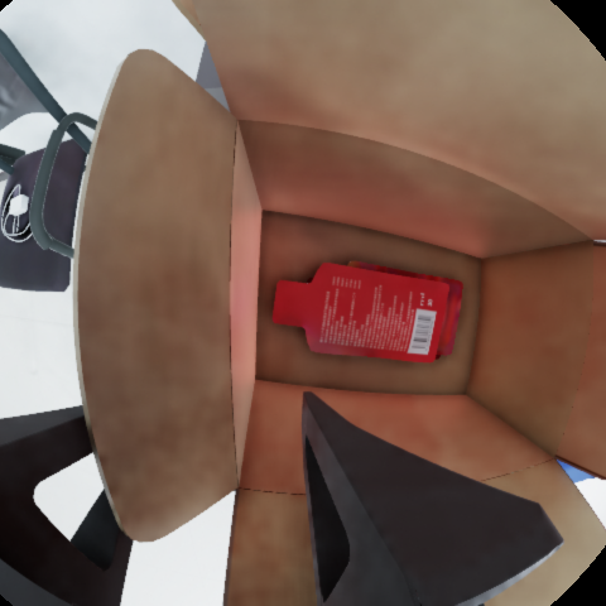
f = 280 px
- Is the red sachet at (347, 307) left or right of the gripper, and by how much?
(A) left by 6.6 cm (B) right by 6.6 cm
- B
- Is the point at (571, 294) left or right of the gripper, and by how much?
(A) right by 21.0 cm (B) left by 21.0 cm
- A
- Is the point at (368, 120) left or right of the gripper, and by how much?
(A) right by 4.7 cm (B) left by 4.7 cm
- A
- Is the point at (415, 205) left or right of the gripper, and by how much?
(A) right by 9.8 cm (B) left by 9.8 cm
- A
- Along the approach axis only, how far from the fingertips to the red sachet at (347, 307)?
(A) 6.3 cm (B) 3.4 cm (C) 21.6 cm (D) 11.6 cm
- D
- how far ahead along the gripper direction is the point at (415, 205)
(A) 8.2 cm (B) 17.9 cm
- A
- how far till the fingertips are even with the point at (368, 120)
[centimetres]
- 1.7 cm
